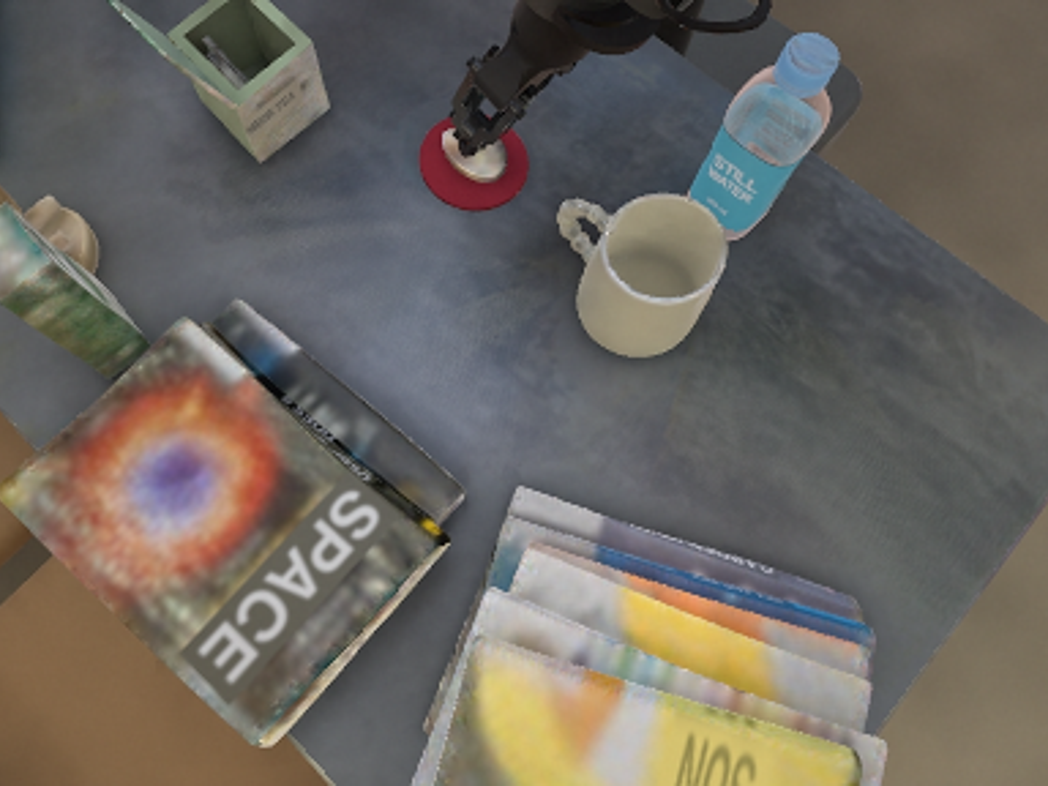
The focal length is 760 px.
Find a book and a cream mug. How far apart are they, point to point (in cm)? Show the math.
Book: at (170, 473), depth ≈ 48.6 cm
Cream mug: at (650, 233), depth ≈ 55.2 cm
Offset across the image ≈ 36.2 cm
Depth offset = 55.2 − 48.6 = 6.6 cm
Total distance = √(offset across the image² + depth offset²) = √(36.2² + 6.6²) = 36.8 cm
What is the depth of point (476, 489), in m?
0.53
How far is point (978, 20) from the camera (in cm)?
158.2
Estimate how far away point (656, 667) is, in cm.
41.2
